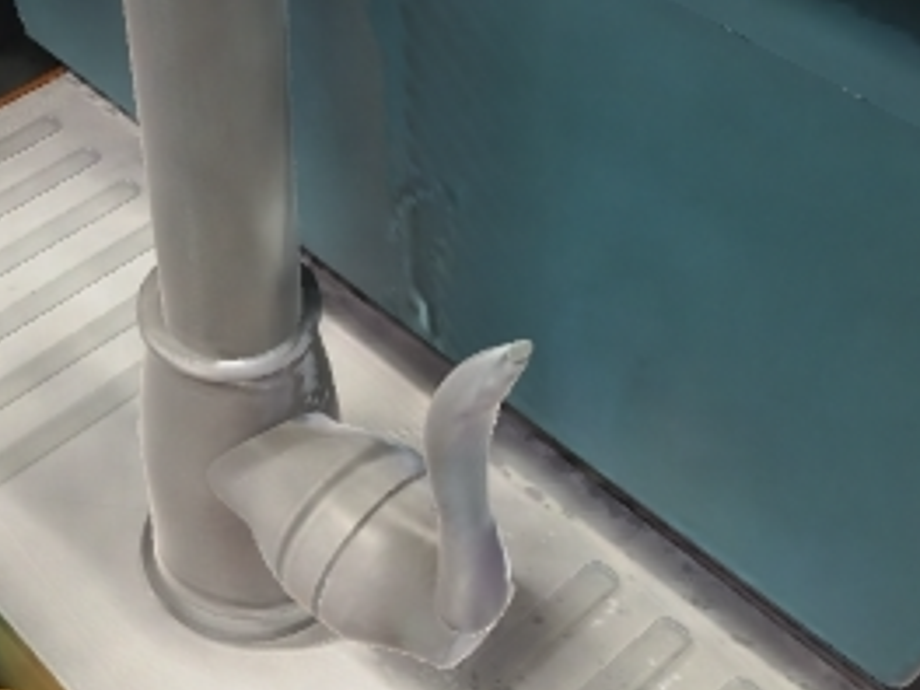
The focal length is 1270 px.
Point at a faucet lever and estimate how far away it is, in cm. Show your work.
Location: (355, 534)
Edges: (375, 430), (457, 663)
Apparent size = √((457 − 375)² + (663 − 430)²) = 247 px
Real size ≈ 4.0 cm
Distance = focal length × real size ÷ apparent size = 1270 × 4.0 ÷ 247 = 20.6 cm
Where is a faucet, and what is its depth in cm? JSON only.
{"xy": [187, 425], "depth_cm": 21.5}
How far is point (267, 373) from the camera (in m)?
0.205
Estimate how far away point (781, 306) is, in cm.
15.7
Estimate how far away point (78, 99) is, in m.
0.362
